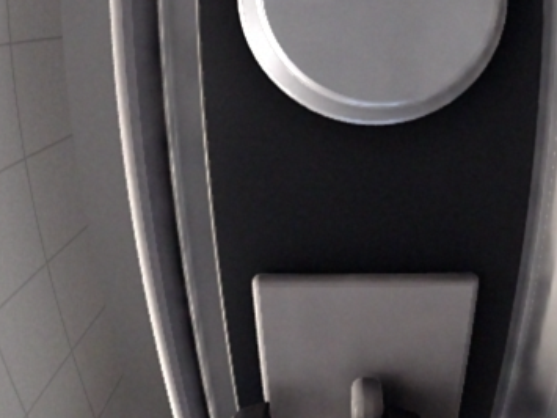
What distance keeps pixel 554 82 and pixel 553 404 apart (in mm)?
75

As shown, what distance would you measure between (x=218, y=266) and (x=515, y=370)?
0.264ft

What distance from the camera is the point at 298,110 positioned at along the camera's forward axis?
10.0cm

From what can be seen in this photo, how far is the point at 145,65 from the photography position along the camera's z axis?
3.99 inches

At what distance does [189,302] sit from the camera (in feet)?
0.41

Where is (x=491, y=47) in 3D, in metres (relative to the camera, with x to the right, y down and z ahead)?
(0.039, -0.030, 0.085)

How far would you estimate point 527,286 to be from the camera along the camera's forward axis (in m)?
0.11

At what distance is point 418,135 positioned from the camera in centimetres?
9.9

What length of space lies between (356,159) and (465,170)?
0.075 feet

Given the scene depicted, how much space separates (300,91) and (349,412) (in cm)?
7.9

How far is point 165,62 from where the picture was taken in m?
0.10

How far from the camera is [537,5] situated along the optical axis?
3.38 inches

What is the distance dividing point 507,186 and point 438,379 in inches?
1.94

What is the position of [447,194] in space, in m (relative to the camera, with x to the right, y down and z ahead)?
(0.035, -0.003, 0.102)

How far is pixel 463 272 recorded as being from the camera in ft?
0.35

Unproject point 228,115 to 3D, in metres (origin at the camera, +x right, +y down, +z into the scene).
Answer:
(-0.010, -0.019, 0.102)

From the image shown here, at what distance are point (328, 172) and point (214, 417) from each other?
80mm

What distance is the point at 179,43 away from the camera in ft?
0.33
